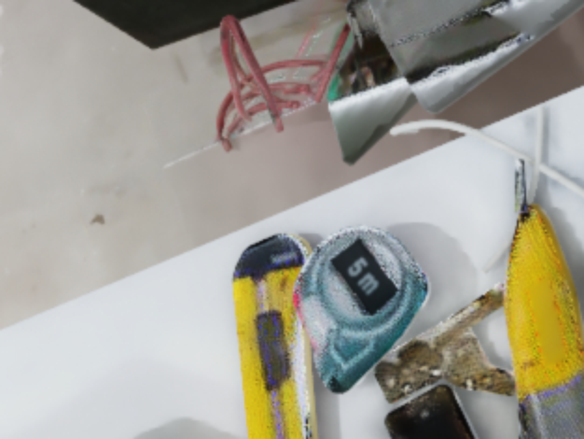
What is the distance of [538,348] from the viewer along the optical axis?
253 millimetres

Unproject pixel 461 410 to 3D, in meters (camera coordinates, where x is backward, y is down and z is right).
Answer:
(-0.275, 0.088, 0.080)

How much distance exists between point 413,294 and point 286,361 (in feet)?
0.239

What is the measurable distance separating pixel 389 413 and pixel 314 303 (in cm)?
6.3

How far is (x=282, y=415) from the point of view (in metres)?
0.300

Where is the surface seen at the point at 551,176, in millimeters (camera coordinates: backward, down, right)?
(-273, -20, 128)

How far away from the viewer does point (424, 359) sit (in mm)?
287

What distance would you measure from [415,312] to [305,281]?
0.176 ft

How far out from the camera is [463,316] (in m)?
0.282

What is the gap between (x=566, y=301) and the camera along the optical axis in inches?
10.06

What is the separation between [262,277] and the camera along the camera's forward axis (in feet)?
1.009

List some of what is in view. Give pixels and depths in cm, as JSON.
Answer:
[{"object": "tape measure", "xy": [368, 307], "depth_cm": 27.6}]

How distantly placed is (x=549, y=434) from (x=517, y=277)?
2.67 inches

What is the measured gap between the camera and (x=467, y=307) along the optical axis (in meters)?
0.281

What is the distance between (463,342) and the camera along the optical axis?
0.281m
